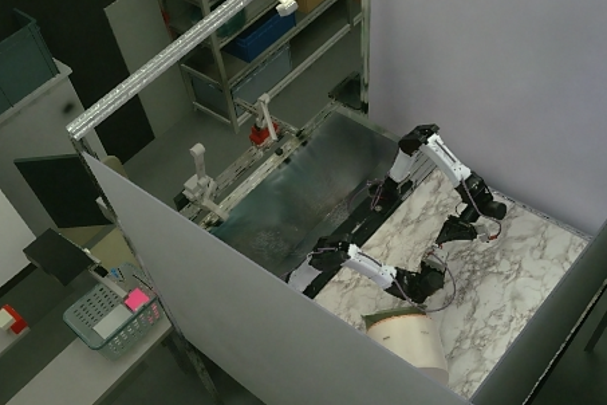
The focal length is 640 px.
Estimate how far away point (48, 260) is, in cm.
209.5
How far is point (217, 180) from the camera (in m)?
2.655
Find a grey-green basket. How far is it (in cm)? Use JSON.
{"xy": [87, 333], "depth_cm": 228.2}
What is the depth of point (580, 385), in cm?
276.3
